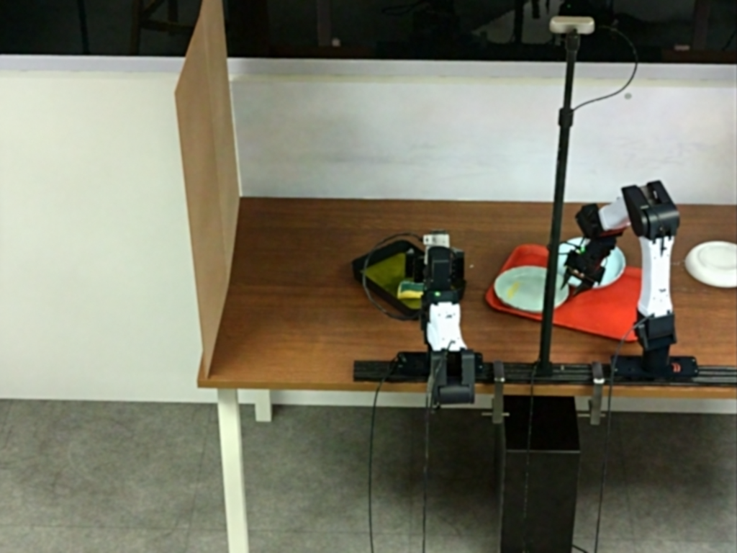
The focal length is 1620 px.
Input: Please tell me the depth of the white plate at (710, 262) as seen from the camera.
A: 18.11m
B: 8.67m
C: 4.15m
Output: C: 4.15m
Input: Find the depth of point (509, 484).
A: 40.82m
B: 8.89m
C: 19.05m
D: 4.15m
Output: D: 4.15m
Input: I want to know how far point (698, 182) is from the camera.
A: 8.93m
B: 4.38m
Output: B: 4.38m
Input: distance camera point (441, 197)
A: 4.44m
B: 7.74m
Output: A: 4.44m
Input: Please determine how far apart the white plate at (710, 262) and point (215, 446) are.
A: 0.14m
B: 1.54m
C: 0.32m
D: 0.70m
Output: B: 1.54m
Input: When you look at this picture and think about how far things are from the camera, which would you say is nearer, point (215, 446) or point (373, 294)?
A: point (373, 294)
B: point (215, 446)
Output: A: point (373, 294)
